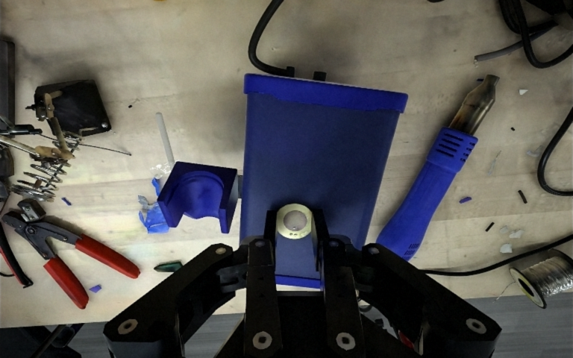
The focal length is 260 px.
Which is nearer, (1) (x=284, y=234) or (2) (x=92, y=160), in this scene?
(1) (x=284, y=234)

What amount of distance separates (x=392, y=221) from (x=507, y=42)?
216mm

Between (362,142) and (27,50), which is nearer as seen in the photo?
(362,142)

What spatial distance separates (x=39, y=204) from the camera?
0.338 m

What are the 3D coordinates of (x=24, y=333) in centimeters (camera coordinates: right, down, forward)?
(-99.0, 58.2, 100.0)

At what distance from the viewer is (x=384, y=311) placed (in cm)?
12.4

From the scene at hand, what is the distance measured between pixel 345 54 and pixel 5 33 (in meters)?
0.343

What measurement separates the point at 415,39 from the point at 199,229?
330 mm

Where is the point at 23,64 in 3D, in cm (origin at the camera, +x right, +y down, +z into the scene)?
(-27.5, -12.0, 27.7)

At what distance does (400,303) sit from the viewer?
0.114 meters

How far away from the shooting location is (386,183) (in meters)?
0.322

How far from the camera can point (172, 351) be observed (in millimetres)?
91

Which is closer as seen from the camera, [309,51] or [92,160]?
[309,51]

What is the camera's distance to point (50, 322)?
0.414 meters

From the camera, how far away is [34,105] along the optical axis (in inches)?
8.87

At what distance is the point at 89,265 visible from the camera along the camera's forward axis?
0.372m

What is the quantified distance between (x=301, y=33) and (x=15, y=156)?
0.360 metres

